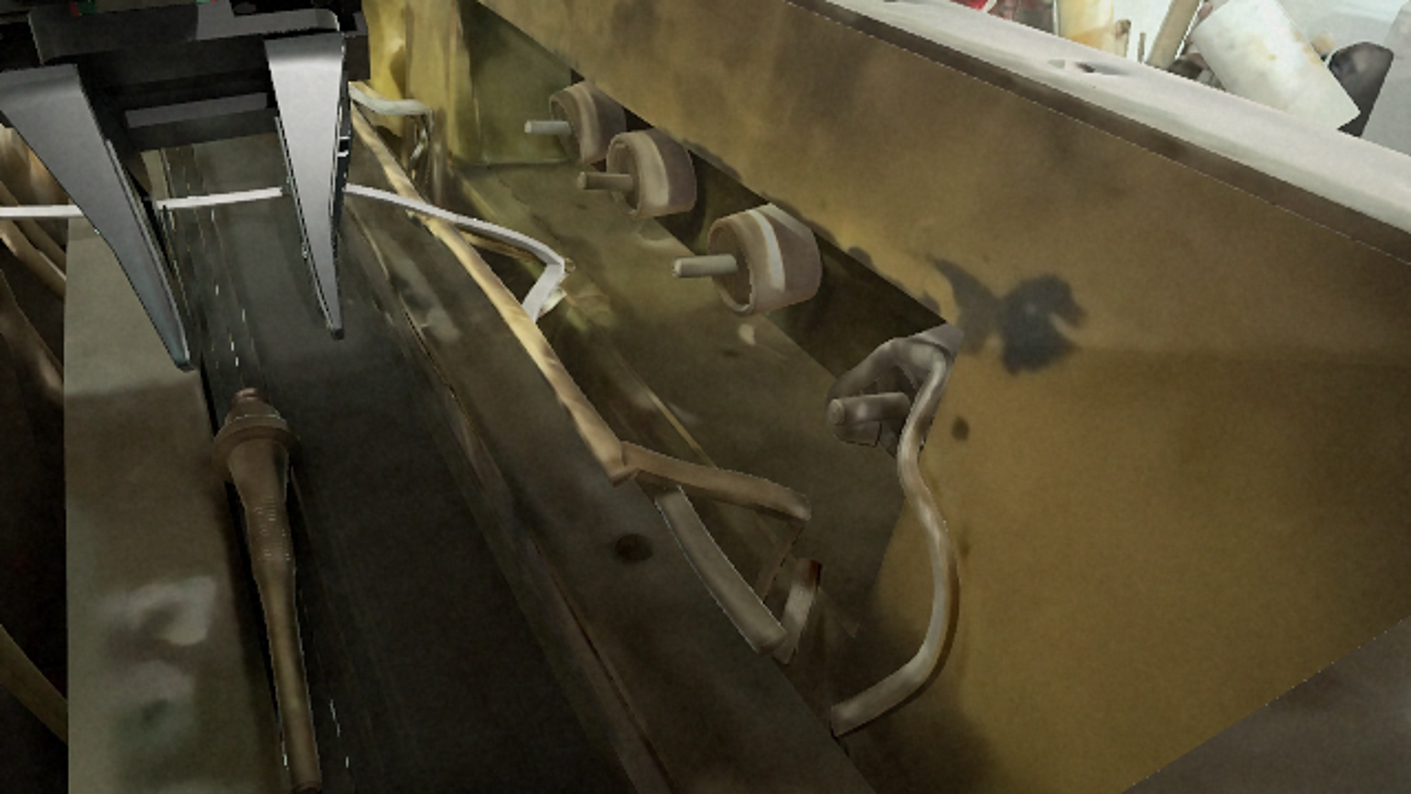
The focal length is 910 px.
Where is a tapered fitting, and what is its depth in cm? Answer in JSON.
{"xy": [252, 451], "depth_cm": 26.3}
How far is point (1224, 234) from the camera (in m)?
0.16
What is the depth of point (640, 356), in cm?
41.1
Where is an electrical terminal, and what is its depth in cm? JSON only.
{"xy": [781, 265], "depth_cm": 37.9}
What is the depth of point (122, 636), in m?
0.22
